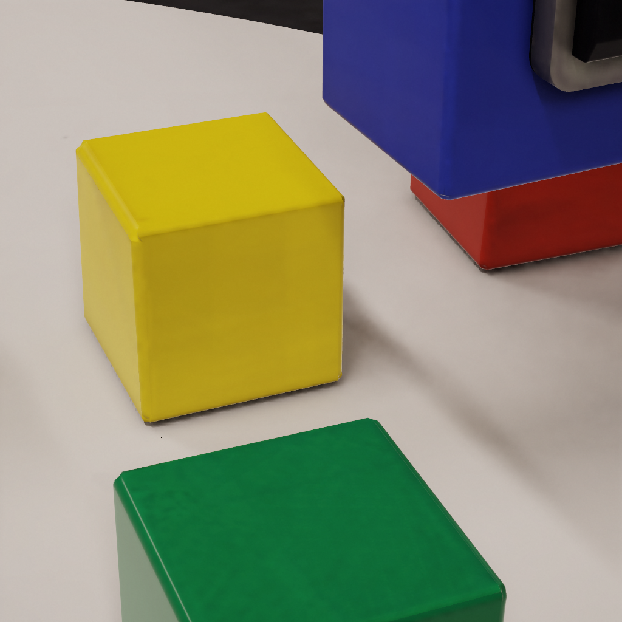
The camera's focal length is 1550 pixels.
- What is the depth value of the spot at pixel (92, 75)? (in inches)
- I'd say 20.5 inches.
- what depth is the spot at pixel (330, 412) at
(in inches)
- Close to 14.2 inches.
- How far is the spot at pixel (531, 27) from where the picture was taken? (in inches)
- It's 10.2 inches away.
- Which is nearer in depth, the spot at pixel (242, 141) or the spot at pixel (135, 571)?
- It looks like the spot at pixel (135, 571) is nearer.
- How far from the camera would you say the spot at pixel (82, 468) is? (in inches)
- About 13.4 inches.
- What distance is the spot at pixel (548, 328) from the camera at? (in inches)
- The depth is 15.5 inches.
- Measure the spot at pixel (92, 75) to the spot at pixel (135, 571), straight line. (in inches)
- Close to 11.7 inches.
